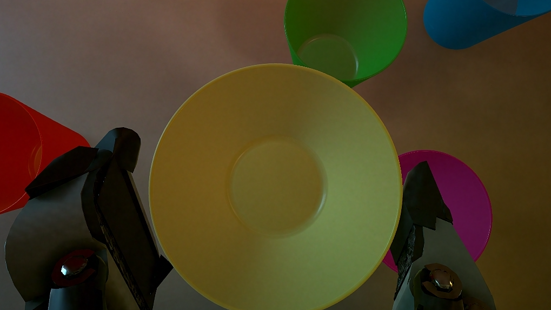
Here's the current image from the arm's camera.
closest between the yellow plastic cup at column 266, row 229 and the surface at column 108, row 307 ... The surface at column 108, row 307.
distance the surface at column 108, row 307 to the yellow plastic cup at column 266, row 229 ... 11.4 centimeters.
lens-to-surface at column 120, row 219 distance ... 9.4 centimeters.
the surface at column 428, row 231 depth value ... 9.7 centimeters.
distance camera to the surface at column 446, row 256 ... 9.1 centimeters.
